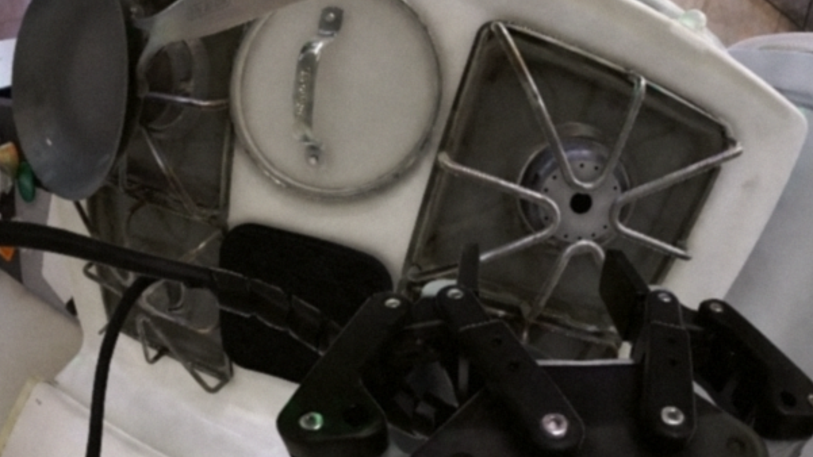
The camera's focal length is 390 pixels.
Query: how far should the hand go to the side and up or down to be in front of the grey frying pan at [84, 56]
Report lengths in cm. Use signs: + is left and up.
Result: [37.6, 15.3]
Query: Where's the glass lid at [299, 102] relative to the claw, left or right?
Result: left
Query: Depth to the grey frying pan at [84, 56], please. Report lengths in cm.
Result: 19.6
Query: Estimate the sideways and vertical offset of the grate at [163, 338] from the gripper's line of sight. Report lengths in cm. Positive means left and up.
Result: [36.8, -15.1]
Query: What advance is still needed to bring the fingertips level with the glass lid at [299, 102]? Report lengths in cm.
Result: 8.7
